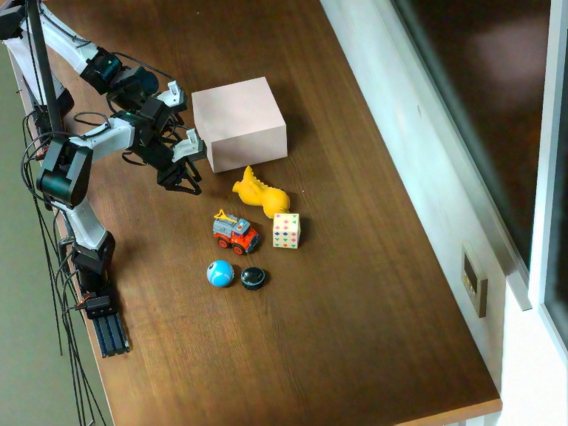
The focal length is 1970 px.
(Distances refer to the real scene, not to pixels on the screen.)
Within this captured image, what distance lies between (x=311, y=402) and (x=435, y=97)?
2.361 ft

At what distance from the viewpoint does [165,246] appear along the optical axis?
454.8 centimetres

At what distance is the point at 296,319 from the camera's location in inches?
172.31

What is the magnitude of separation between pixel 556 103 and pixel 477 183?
65.8 centimetres

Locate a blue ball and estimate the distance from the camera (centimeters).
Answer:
[225, 271], 441.5 centimeters

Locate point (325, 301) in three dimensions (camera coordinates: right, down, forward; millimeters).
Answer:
(94, 198, 4412)

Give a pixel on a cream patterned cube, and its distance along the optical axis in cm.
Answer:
(284, 222), 450.7 cm

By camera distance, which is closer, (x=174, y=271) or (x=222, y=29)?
(x=174, y=271)

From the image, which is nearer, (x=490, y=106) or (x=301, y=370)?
(x=490, y=106)

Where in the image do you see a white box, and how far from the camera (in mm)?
(246, 123), 4677 mm

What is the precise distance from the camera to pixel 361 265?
176.52 inches

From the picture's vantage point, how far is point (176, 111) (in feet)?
14.917

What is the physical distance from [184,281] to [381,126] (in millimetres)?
658

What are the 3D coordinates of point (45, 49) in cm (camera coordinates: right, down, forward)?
(-51.4, -35.3, 424.5)

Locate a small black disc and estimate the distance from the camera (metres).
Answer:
[251, 276], 4.430 metres

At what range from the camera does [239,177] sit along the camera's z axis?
469.8cm

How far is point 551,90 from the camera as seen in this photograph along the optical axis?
136.76 inches

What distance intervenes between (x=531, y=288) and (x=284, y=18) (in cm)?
147.4

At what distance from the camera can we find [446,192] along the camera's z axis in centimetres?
427.8

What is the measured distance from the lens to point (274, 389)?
4240 millimetres

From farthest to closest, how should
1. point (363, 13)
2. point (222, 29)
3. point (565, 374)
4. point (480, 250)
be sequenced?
point (222, 29)
point (363, 13)
point (480, 250)
point (565, 374)
